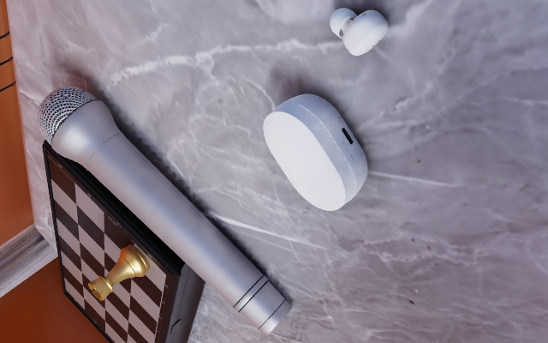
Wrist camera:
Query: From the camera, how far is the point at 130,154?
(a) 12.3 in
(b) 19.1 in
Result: b
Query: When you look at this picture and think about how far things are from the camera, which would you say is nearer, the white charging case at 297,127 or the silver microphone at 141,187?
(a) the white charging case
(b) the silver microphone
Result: a
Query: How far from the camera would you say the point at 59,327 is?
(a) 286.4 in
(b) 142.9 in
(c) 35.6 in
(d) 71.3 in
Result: c
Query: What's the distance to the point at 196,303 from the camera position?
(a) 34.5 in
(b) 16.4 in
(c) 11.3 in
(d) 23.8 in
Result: d
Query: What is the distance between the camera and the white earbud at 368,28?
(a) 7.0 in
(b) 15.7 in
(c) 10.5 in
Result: c
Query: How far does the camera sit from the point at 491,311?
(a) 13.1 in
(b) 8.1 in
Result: a
